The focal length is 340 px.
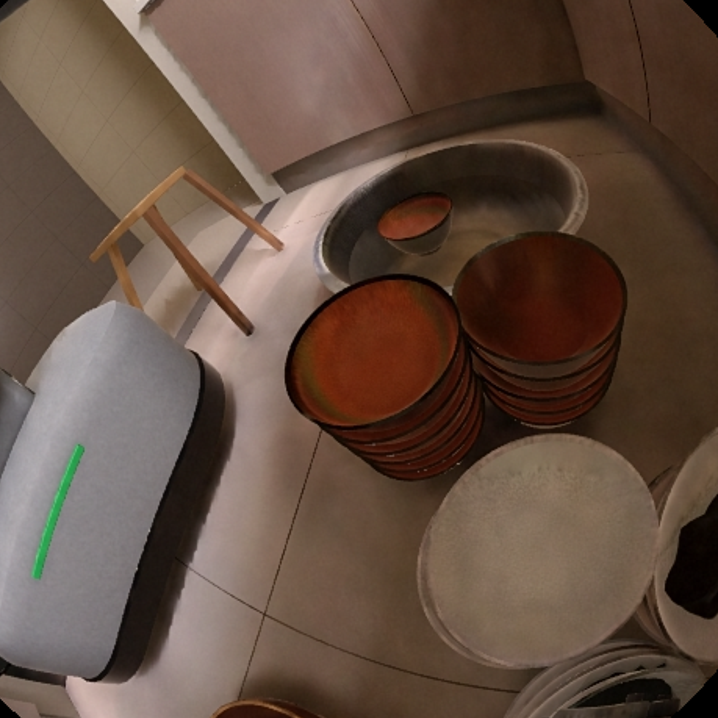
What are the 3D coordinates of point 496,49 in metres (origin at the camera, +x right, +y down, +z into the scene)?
(0.327, -0.706, 0.492)

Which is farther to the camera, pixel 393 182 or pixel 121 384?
pixel 393 182

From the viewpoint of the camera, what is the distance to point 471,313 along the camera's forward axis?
9.24 inches

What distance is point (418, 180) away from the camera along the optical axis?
0.513 metres

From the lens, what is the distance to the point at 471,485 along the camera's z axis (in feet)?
0.548

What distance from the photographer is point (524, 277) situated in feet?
0.800

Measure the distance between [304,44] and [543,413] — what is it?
3.073 ft

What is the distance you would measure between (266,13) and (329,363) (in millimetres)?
918

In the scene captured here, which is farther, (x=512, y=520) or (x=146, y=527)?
(x=146, y=527)

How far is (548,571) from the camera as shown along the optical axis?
138mm

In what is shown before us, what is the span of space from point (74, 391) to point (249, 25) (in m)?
0.932

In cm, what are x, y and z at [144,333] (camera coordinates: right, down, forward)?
(-26.0, -3.0, 35.1)

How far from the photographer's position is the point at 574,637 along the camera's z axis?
9.9cm

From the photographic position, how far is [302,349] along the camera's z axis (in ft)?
0.811

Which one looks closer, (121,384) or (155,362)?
(121,384)

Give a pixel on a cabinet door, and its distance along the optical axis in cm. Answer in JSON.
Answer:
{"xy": [297, 44], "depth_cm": 57.3}

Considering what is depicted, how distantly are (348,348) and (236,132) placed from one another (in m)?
0.960

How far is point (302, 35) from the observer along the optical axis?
1.801ft
